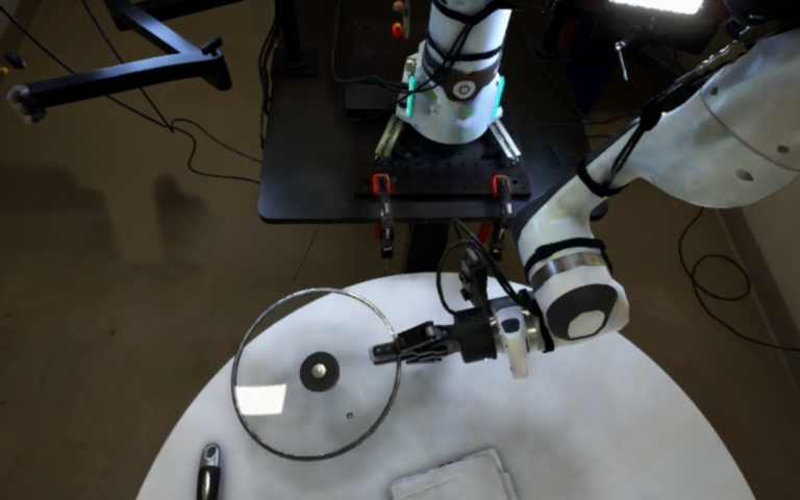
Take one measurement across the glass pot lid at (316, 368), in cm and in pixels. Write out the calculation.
Physical span ≈ 24.6 cm
Endpoints: (316, 288), (316, 461)
Span in pixels = 461 - 288 = 173 px
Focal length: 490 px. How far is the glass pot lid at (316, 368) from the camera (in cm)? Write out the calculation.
Depth = focal length · physical span / span in pixels = 490 · 24.6 / 173 = 69.7 cm
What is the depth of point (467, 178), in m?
0.838
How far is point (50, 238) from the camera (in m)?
1.662
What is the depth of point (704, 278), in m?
1.755
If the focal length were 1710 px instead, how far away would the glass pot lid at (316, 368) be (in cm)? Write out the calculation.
Depth = focal length · physical span / span in pixels = 1710 · 24.6 / 173 = 243.2 cm
